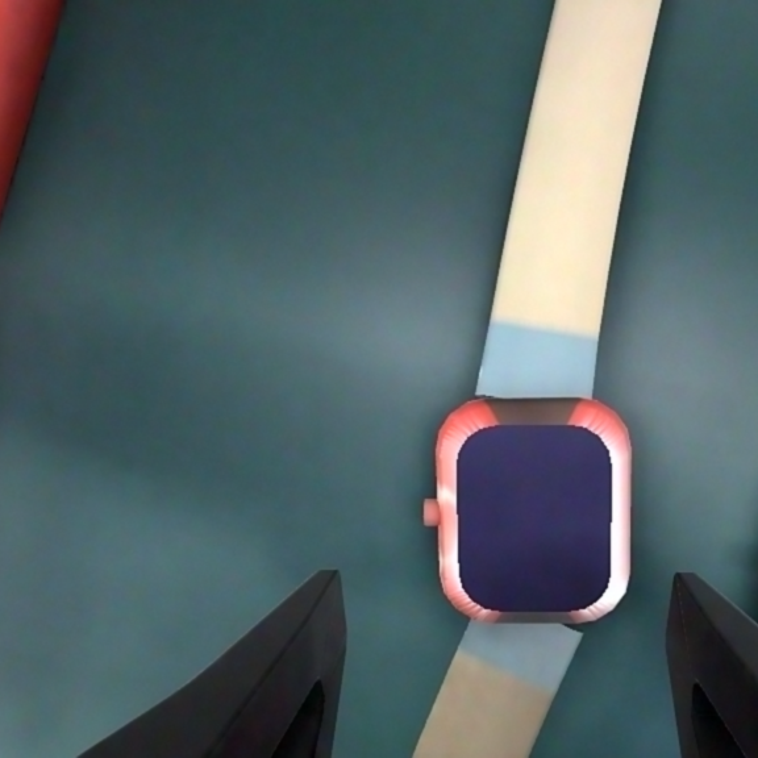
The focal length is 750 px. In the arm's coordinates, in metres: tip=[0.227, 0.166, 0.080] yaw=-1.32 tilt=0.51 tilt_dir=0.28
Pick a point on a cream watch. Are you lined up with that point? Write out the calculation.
Cream watch: pixel (548, 516)
Going straight down, the gripper lands at: (507, 564)
Gap right in the picture ~ 0.007 m
Gap up in the picture ~ 0.008 m
Picture right, in the arm's axes = (cos(yaw), sin(yaw)) = (cos(-1.32), sin(-1.32)) = (0.248, -0.969)
Picture up, in the arm's axes = (-sin(yaw), cos(yaw)) = (0.969, 0.248)
Move = gap right * picture right + gap up * picture up = 0.007 * (0.248, -0.969) + 0.008 * (0.969, 0.248) = (0.009, -0.005) m
Goal = tip + move = (0.227, 0.166) + (0.009, -0.005) = (0.236, 0.161) m
Distance to move = sqrt(0.009**2 + (-0.005)**2) = 0.010 m
Lined up (within 0.02 m)? 0.010 < 0.02, so yes
